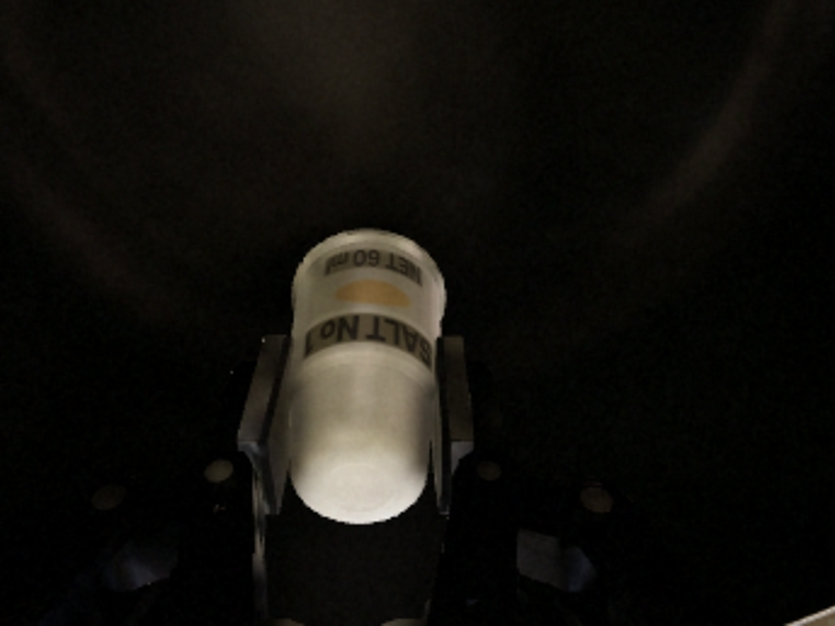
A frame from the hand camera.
What's the minimum gripper opening that fits around the white bottle?
(A) 3.3 cm (B) 4.7 cm
(A) 3.3 cm
